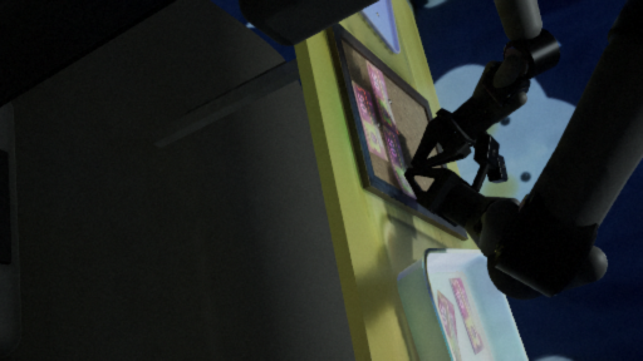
Input: How far from the camera would you say pixel x=457, y=85 is?
Output: ~1.64 m
Input: Which has the larger distance to the camera, the white tray at x=436, y=271 or pixel x=19, y=212?
Output: Pixel x=19, y=212
Input: how far the pink coupon at x=383, y=107 from the white tray at x=436, y=271
Output: ~0.29 m
Input: What's the depth of the pink coupon at x=383, y=107 in this frame?
Output: ~1.24 m
Input: Which one is closer up, the cork board at x=340, y=43 or pixel x=163, y=280?
Output: The cork board at x=340, y=43
